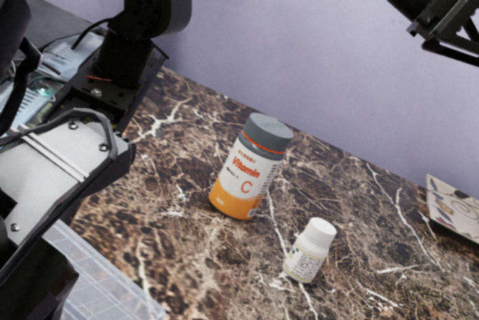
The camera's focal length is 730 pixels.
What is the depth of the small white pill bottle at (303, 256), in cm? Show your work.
Real size ~ 3.3 cm
Endpoints: (291, 249), (320, 266)
Size in pixels = sqrt((320 - 291)**2 + (266 - 249)**2) = 34 px
Depth = focal length * real size / size in pixels = 730 * 3.3 / 34 = 70.9 cm
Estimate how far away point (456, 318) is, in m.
0.809
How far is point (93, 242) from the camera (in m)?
0.617
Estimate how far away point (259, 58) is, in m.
1.173
